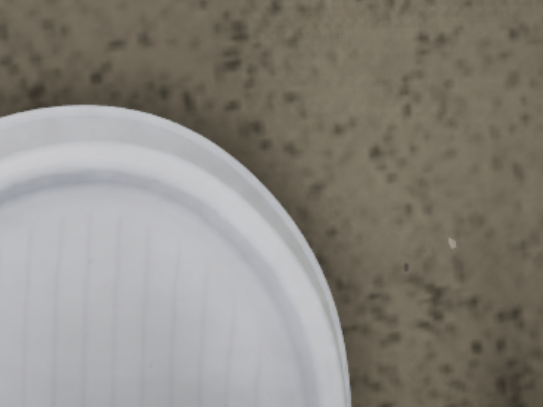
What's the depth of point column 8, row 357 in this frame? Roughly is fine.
7 in

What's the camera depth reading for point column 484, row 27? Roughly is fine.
9 in

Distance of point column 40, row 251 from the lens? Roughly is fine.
7 in

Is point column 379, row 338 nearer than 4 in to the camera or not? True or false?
False

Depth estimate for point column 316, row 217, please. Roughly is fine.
8 in

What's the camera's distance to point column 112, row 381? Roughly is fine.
7 in

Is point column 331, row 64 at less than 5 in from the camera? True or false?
False

